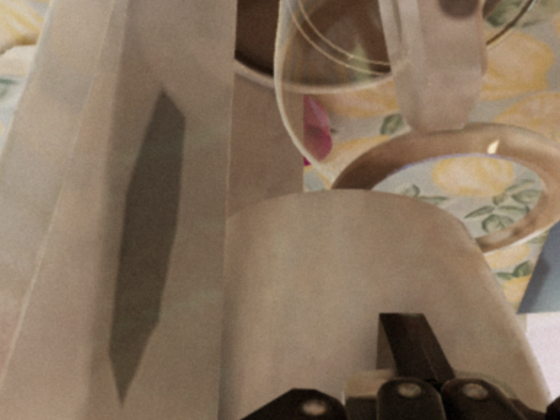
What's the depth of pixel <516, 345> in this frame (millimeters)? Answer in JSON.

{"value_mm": 200}

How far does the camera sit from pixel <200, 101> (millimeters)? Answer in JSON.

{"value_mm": 221}

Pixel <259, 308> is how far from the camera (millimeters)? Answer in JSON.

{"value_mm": 193}

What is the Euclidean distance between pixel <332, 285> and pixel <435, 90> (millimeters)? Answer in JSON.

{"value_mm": 68}

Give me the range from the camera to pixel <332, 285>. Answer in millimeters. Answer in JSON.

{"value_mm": 192}

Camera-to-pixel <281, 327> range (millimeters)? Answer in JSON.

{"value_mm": 186}

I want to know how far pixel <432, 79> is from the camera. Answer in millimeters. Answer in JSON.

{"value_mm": 195}

